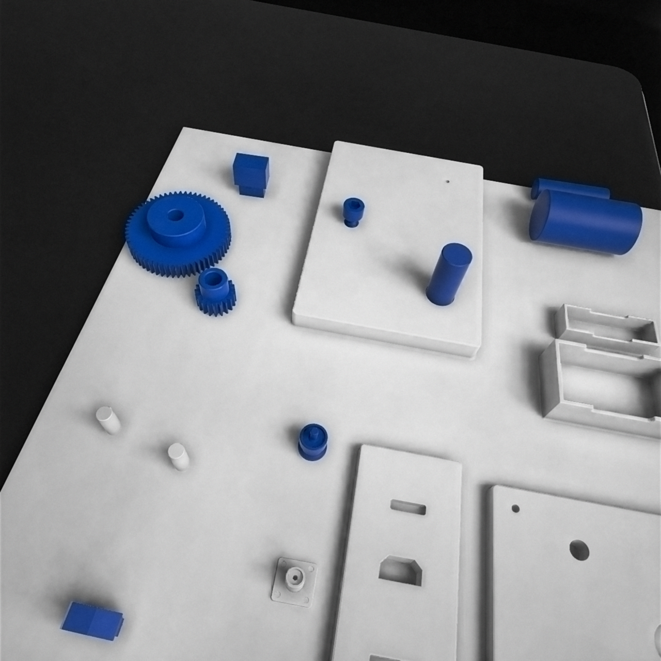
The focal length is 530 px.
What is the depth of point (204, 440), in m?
0.262
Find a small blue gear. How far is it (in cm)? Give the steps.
Pixel: (220, 297)
Edge pixels: (212, 268), (217, 313)
Apparent size = √((217 - 212)² + (313 - 268)²) = 45 px
True size ≈ 2.7 cm
Distance = focal length · true size / apparent size = 530 · 2.7 / 45 = 31.8 cm
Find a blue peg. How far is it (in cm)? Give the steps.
Pixel: (437, 286)
Edge pixels: (435, 268), (462, 280)
Apparent size = √((462 - 435)² + (280 - 268)²) = 30 px
True size ≈ 1.6 cm
Distance = focal length · true size / apparent size = 530 · 1.6 / 30 = 28.3 cm
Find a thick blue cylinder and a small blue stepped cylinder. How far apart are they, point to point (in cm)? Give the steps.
Thick blue cylinder: pixel (564, 220), depth ≈ 32.6 cm
Small blue stepped cylinder: pixel (314, 432), depth ≈ 24.6 cm
Gap across the image ≈ 19.1 cm
Depth gap = 32.6 - 24.6 = 8.0 cm
Distance = √(gap across the image² + depth gap²) = √(19.1² + 8.0²) = 20.7 cm
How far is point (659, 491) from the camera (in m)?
0.267
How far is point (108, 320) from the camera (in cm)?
29.4
